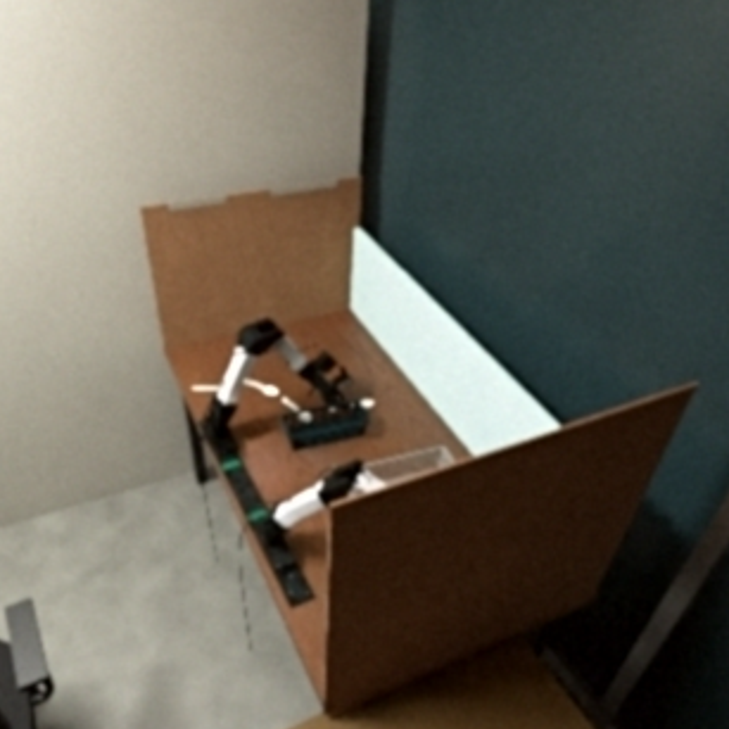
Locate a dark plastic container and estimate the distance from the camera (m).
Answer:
(333, 433), 2.302 m

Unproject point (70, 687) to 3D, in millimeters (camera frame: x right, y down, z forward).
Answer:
(-1052, 1159, 2318)

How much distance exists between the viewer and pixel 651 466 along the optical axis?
1578 mm

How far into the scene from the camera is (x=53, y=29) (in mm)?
1974

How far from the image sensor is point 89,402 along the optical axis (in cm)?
270.7

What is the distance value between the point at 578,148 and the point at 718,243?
480mm

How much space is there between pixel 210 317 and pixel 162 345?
22.3 cm

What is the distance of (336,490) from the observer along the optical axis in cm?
164.8

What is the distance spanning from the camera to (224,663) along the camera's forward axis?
2.422m

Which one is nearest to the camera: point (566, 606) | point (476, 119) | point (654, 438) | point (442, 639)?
point (654, 438)

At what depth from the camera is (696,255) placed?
1598 mm

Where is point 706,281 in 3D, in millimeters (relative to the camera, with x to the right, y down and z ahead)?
(798, -188, 1591)

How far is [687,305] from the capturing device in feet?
5.417

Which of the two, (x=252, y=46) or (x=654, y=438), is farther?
(x=252, y=46)

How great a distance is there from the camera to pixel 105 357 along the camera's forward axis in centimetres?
262.7

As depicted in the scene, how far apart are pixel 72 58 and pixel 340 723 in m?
1.986

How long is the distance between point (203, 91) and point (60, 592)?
1.958 metres
